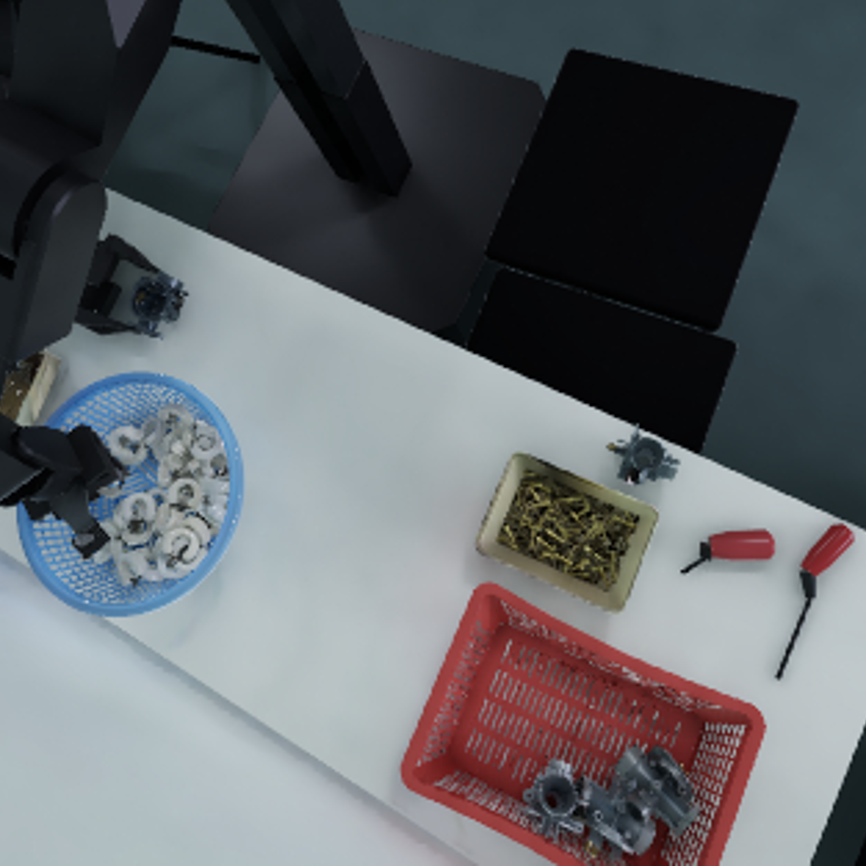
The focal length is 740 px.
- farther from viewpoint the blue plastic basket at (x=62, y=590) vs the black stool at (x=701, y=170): the black stool
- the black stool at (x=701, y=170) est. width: 0.41m
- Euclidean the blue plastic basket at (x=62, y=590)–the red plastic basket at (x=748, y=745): 0.74m
